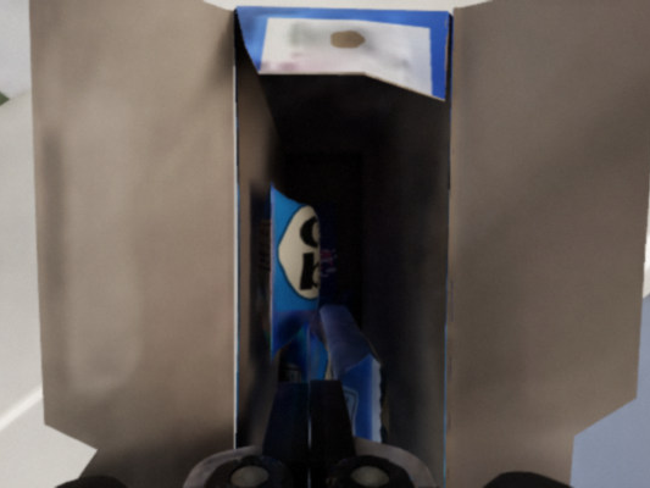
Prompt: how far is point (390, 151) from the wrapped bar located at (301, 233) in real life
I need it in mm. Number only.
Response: 51

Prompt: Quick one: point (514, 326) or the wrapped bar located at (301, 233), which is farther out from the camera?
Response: wrapped bar located at (301, 233)

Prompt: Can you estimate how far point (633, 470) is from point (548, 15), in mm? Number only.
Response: 1452

